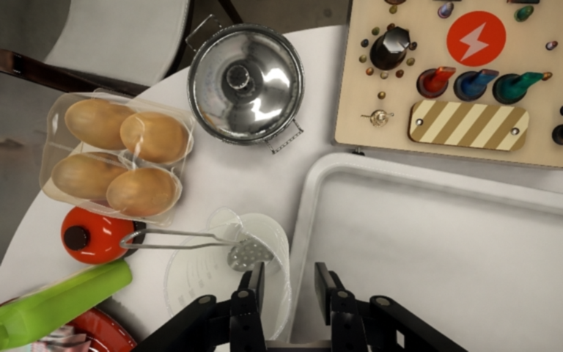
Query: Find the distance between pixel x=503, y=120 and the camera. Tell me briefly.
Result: About 15.6 centimetres from the camera.
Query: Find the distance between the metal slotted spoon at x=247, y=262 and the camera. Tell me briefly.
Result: About 20.6 centimetres from the camera.
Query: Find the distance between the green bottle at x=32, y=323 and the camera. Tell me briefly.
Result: About 15.0 centimetres from the camera.
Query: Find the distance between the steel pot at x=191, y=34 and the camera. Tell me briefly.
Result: About 17.4 centimetres from the camera.
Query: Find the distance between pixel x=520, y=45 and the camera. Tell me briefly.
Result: About 15.8 centimetres from the camera.
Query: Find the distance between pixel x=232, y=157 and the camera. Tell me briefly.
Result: About 21.5 centimetres from the camera.
